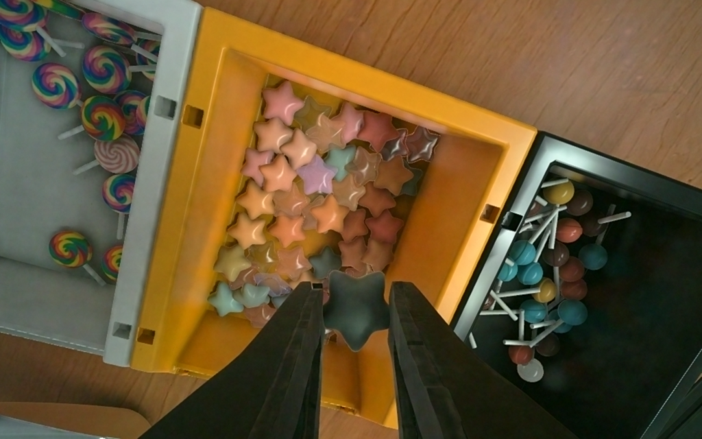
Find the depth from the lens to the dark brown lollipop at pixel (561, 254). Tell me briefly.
Around 21.9 cm.

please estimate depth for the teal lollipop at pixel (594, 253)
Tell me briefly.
About 22.3 cm from the camera.

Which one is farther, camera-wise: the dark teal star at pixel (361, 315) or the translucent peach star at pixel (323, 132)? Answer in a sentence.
It would be the translucent peach star.

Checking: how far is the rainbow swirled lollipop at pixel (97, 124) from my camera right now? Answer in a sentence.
That's 18.8 cm.

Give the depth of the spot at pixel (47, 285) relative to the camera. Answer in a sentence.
I'd say 20.9 cm.

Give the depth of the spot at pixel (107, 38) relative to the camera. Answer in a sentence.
It's roughly 18.1 cm from the lens.

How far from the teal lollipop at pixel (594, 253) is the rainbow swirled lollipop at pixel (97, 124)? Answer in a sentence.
That's roughly 27.5 cm.

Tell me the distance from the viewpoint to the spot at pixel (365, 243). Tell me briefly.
Roughly 22.6 cm.

